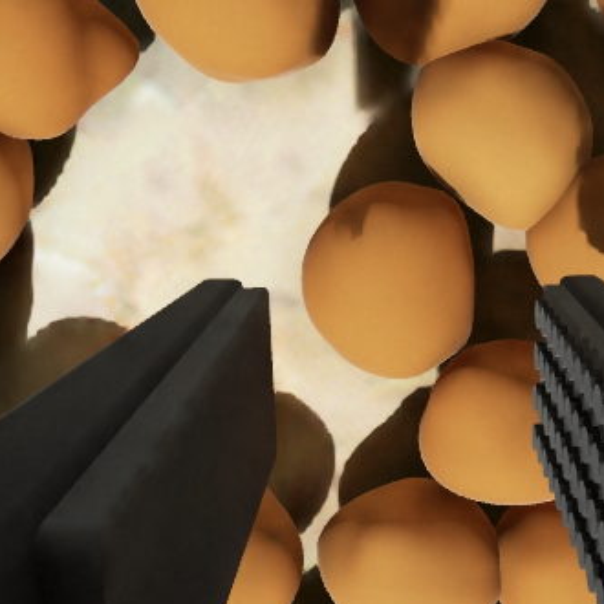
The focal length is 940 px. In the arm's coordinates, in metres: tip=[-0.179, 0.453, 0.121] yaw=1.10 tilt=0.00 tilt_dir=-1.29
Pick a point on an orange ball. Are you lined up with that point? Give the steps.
Orange ball: pixel (355, 295)
Where the gripper would land: (402, 316)
Gap right in the picture ~ -0.007 m
Gap up in the picture ~ 0.003 m
Picture right, in the arm's axes = (cos(yaw), sin(yaw)) = (cos(1.10), sin(1.10)) = (0.454, 0.891)
Picture up, in the arm's axes = (-sin(yaw), cos(yaw)) = (-0.891, 0.454)
Move = gap right * picture right + gap up * picture up = -0.007 * (0.454, 0.891) + 0.003 * (-0.891, 0.454) = (-0.006, -0.005) m
Goal = tip + move = (-0.179, 0.453) + (-0.006, -0.005) = (-0.185, 0.448) m
Length of the move = sqrt((-0.006)**2 + (-0.005)**2) = 0.008 m
Lined up (within 0.02 m)? 0.008 < 0.02, so yes
